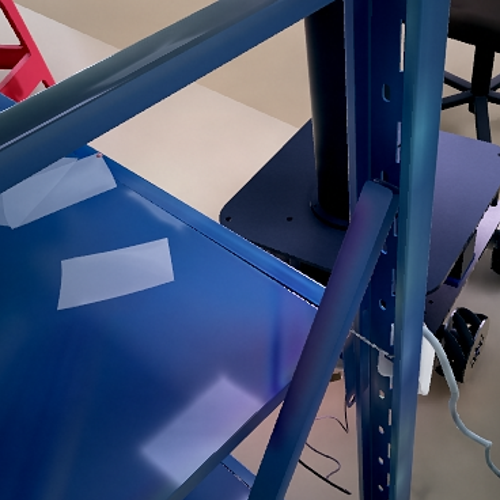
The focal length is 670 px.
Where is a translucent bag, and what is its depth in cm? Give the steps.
Pixel: (91, 288)
Edge pixels: (61, 285), (170, 261)
Size in pixels = √((170 − 61)² + (285 − 261)²) = 112 px
Actual size ≈ 9.6 cm
Depth = focal length × actual size / size in pixels = 670 × 9.6 / 112 = 57.4 cm
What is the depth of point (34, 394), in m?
0.503
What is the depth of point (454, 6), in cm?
153.1
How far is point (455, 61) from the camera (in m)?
2.246
